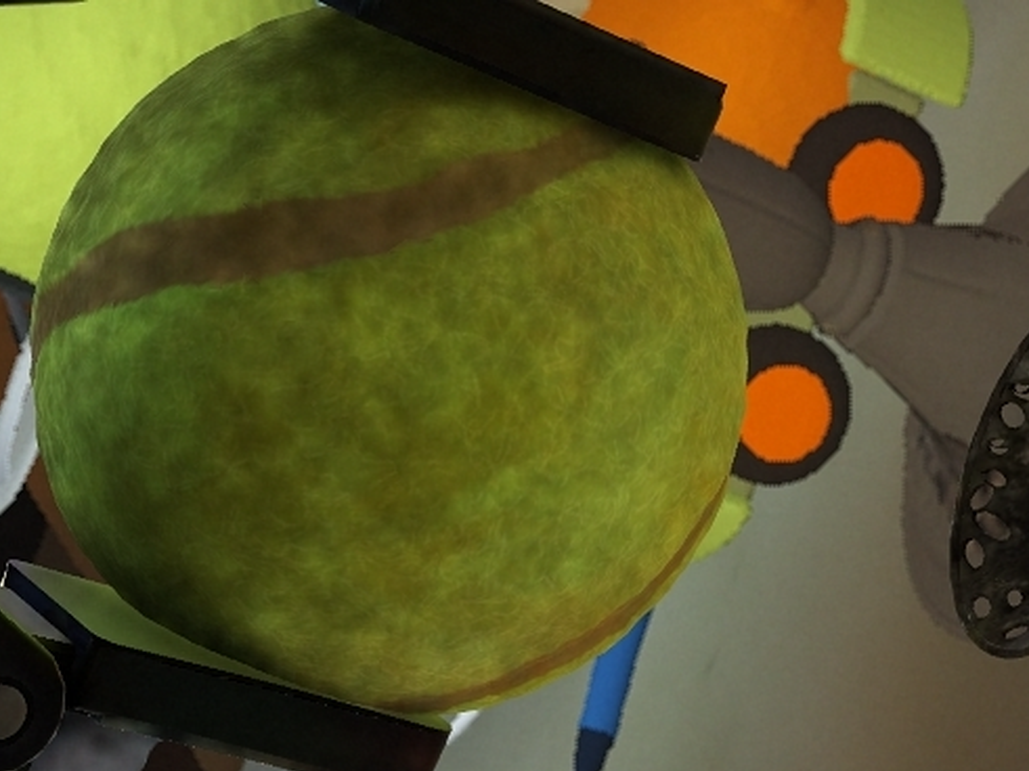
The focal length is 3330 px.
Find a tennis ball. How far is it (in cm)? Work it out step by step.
Position in the image: (445, 290)
Edges: (52, 236), (714, 517)
Span in pixels = √((714 - 52)² + (517 - 236)²) = 719 px
Physical span ≈ 6.2 cm
Depth = focal length × physical span / span in pixels = 3330 × 6.2 / 719 = 28.7 cm
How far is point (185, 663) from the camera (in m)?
0.278
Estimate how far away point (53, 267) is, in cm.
28.6
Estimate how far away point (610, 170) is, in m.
0.282
